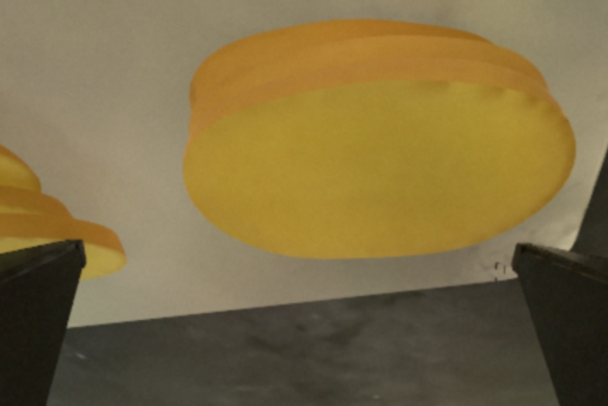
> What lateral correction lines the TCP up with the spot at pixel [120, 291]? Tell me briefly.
Roughly 5.3 cm left for the spot at pixel [120, 291].
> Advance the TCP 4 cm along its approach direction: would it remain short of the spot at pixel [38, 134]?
Nope
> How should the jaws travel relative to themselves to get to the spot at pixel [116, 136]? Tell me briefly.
It needs 4.0 cm left, 1.2 cm up and 2.7 cm forward.
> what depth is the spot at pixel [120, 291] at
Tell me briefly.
Looks like 18.2 cm.
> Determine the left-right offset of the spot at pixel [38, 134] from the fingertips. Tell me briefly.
My estimate is 5.7 cm left.
